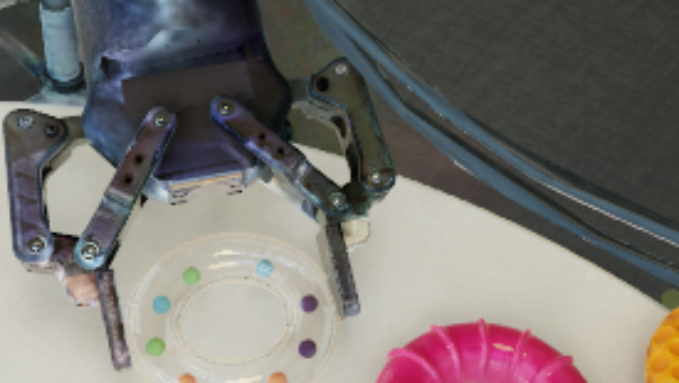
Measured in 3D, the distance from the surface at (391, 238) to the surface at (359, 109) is 8.0 centimeters.
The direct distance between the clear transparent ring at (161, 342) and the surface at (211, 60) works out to 11.3 centimeters.
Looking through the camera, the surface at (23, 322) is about 44.5 centimeters away.
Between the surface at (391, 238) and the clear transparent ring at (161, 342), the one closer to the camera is the clear transparent ring at (161, 342).
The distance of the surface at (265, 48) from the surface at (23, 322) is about 15.0 centimeters.
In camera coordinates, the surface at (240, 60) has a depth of 43.2 centimeters.
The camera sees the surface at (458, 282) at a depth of 47.4 centimeters.
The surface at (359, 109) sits 43.3 centimeters from the camera.
